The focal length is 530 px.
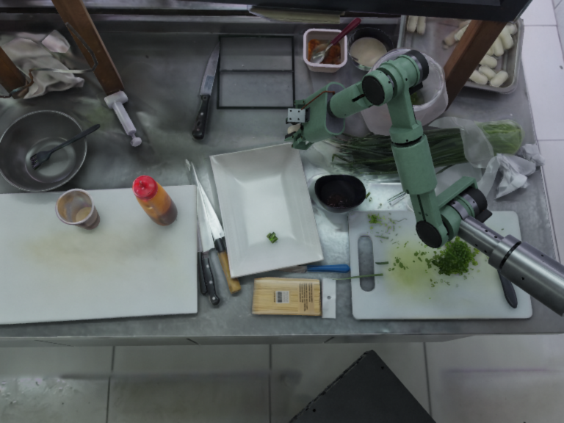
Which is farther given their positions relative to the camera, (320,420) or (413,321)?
(320,420)

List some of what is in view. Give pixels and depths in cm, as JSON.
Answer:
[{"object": "black basting brush", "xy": [37, 161], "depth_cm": 124.3}, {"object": "white cutting board", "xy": [411, 273], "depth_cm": 119.9}, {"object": "white rectangular platter", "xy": [252, 180], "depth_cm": 125.5}, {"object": "crumpled white paper", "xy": [516, 175], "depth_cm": 122.0}]

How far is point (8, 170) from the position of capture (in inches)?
47.76

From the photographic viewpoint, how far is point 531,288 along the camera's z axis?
2.922ft

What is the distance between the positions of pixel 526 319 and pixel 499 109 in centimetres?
52.8

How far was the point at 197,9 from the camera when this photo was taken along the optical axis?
135.3cm

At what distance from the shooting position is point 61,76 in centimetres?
128.9

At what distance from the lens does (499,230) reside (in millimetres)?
1236

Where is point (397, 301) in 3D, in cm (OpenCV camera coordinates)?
(26.0, 20.2, 117.9)

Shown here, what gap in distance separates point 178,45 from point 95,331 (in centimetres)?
74.2

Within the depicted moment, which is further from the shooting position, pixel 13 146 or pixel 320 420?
pixel 320 420

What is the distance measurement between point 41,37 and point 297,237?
0.851 meters

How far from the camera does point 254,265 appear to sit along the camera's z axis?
1.177 metres

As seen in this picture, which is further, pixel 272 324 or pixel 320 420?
pixel 320 420

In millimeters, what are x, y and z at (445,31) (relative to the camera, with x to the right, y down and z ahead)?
(424, -468, 1364)

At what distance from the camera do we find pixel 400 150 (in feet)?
2.941

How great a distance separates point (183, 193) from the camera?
4.046ft

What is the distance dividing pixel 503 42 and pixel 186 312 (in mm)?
1032
